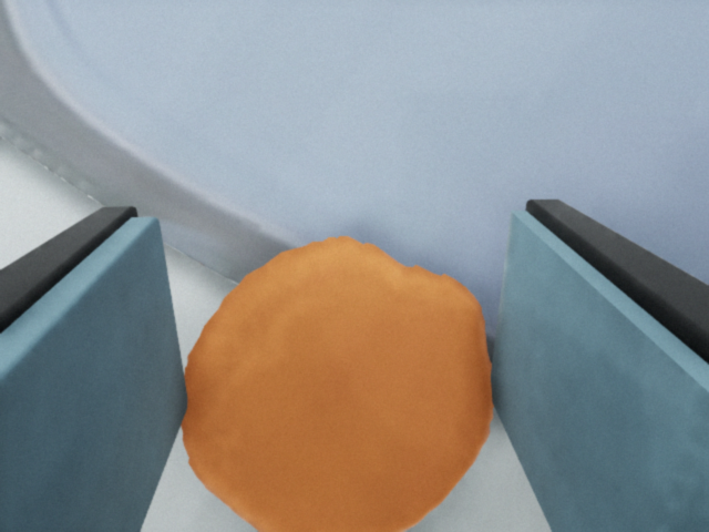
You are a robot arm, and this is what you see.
**Question:** How far away from the viewer does the orange disc seen at (345,370) sit, in cm?
**Answer:** 7.2

**Question:** Report the depth value at the spot at pixel (548,6). Use cm.
**Answer:** 12.0

**Question:** Work out how far the spot at pixel (132,170) is from the camera's viewpoint. Use cm.
**Answer:** 11.2

**Question:** Say how much deeper the spot at pixel (403,49) sits than the spot at pixel (521,267). Use cm.
**Answer:** 5.6

**Question:** Given the spot at pixel (505,296) and the spot at pixel (355,232), return the one closer to the camera.
**Answer:** spot at pixel (505,296)

**Question:** What's the distance to the spot at pixel (496,304) from the camera position, in cm?
**Answer:** 11.2

